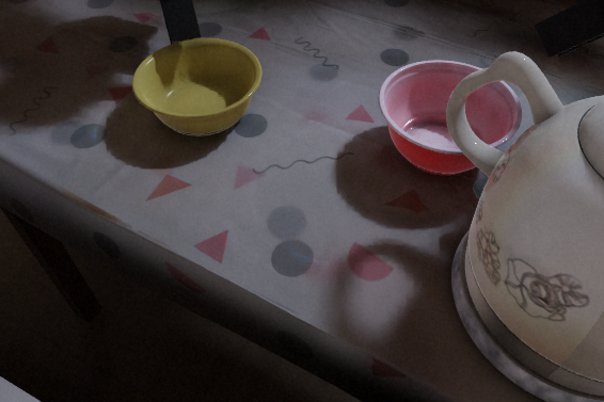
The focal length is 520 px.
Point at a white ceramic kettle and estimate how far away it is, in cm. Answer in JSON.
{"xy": [546, 247], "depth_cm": 26.6}
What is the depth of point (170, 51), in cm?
51.2
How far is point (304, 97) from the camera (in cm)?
52.5
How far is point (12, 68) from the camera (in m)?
0.552
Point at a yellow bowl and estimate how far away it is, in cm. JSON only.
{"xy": [192, 83], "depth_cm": 53.3}
